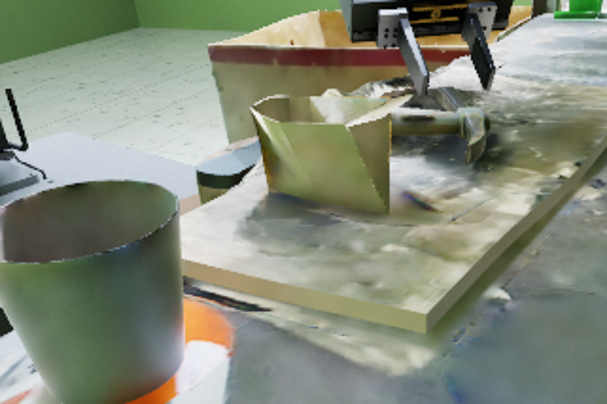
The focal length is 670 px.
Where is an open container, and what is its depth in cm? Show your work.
Pixel: (354, 131)
Edges: (257, 130), (389, 152)
Span in pixels = √((389 - 257)² + (152 - 130)²) = 134 px
Real span ≈ 8.9 cm
Depth = focal length · real span / span in pixels = 670 · 8.9 / 134 = 44.5 cm
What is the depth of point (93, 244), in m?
0.33
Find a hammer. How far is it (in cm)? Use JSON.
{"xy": [435, 121], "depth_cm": 54.3}
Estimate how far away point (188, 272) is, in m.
0.39
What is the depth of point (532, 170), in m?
0.49
